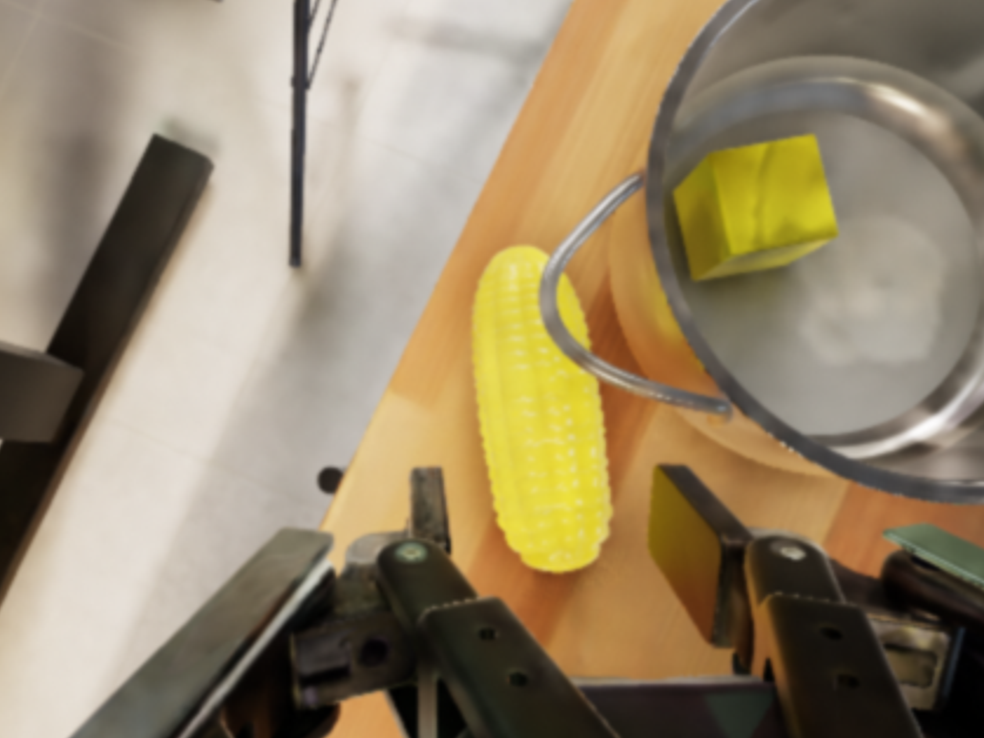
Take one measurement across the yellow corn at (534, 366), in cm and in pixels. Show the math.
True span ≈ 8.9 cm
Edge pixels: (517, 247), (563, 571)
Span in pixels = √((563 − 517)² + (571 − 247)²) = 327 px
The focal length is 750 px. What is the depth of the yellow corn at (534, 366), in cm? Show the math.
Distance from the camera = focal length × true span / span in pixels = 750 × 8.9 / 327 = 20.4 cm
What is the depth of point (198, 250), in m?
0.836
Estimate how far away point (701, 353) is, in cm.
16.8
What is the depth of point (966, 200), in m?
0.228
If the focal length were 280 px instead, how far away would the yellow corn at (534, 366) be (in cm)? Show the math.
Distance from the camera = focal length × true span / span in pixels = 280 × 8.9 / 327 = 7.6 cm
